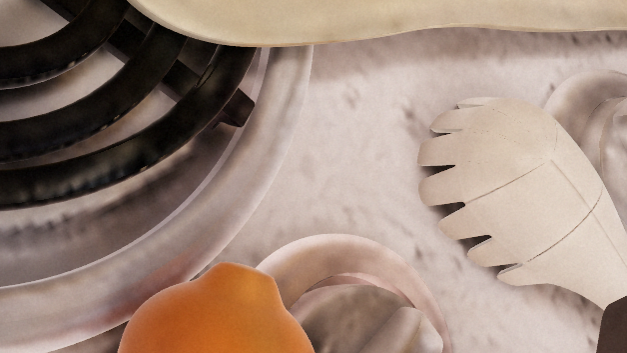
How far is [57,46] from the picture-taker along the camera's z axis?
0.140 metres

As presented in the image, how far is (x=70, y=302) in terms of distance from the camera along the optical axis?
139 mm

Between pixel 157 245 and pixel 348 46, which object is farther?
pixel 348 46

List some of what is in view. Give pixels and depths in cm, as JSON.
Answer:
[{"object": "kitchen utensil", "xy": [582, 237], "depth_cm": 18.7}]

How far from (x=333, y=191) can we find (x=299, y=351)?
5.3cm

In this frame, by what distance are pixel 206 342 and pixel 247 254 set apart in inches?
1.67

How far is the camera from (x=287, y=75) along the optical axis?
0.167 m

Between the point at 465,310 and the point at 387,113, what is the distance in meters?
0.046

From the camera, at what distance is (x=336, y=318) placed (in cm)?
16.6

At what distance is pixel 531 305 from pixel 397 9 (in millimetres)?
78

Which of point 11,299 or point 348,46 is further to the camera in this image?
point 348,46

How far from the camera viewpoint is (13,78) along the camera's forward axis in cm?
13.6

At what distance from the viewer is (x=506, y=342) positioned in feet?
0.664

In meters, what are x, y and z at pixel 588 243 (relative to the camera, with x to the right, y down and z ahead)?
(0.057, 0.014, 0.188)

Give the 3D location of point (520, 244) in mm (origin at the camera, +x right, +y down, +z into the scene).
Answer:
(43, 14, 188)

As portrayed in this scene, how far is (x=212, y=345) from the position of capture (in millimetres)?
131

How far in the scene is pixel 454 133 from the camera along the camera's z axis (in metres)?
0.191

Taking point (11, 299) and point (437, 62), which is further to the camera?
point (437, 62)
